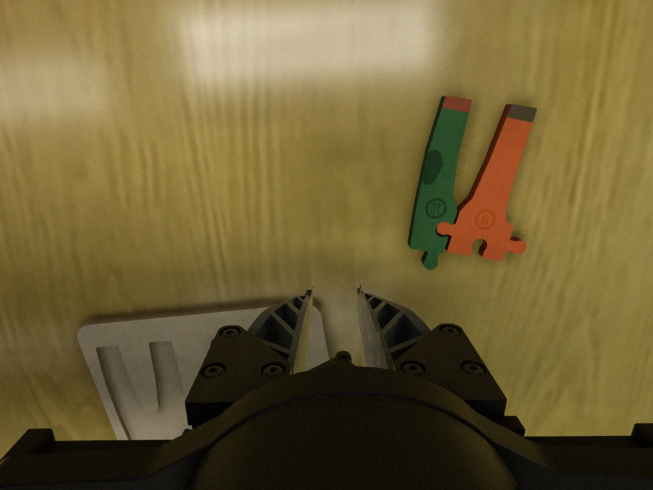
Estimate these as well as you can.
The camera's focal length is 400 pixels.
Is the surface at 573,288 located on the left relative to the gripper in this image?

nope

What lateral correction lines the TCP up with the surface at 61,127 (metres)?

left 0.13 metres

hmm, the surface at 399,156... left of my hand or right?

right

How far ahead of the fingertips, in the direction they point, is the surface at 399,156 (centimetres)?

3 centimetres

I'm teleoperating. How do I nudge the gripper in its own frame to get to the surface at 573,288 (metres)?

right 0.13 metres, down 0.02 metres, forward 0.03 metres

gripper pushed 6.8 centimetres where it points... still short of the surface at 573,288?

nope

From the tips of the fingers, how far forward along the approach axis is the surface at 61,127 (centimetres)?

3 centimetres

